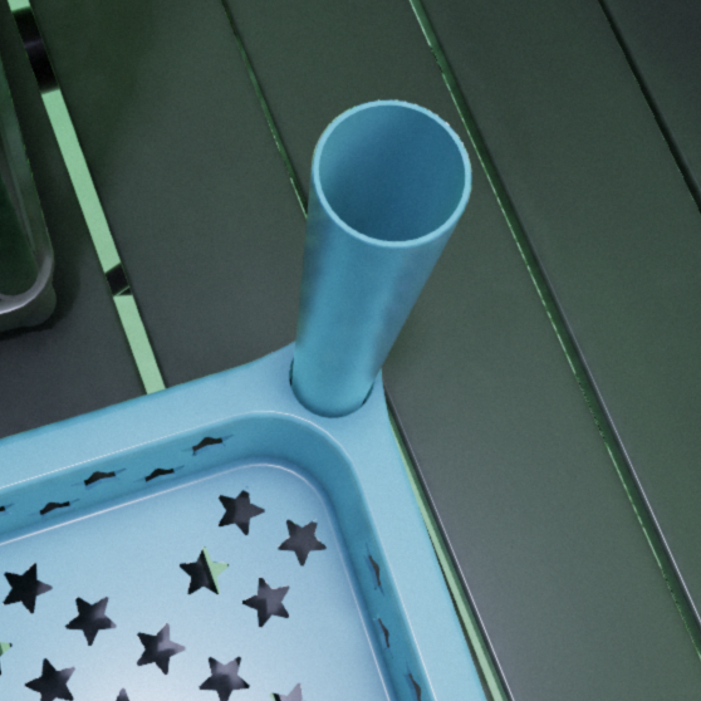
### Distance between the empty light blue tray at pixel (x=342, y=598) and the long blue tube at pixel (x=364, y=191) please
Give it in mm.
around 133 mm

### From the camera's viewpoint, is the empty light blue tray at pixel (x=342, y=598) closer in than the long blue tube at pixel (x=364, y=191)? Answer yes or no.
no

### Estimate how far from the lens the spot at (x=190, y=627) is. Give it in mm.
around 282 mm

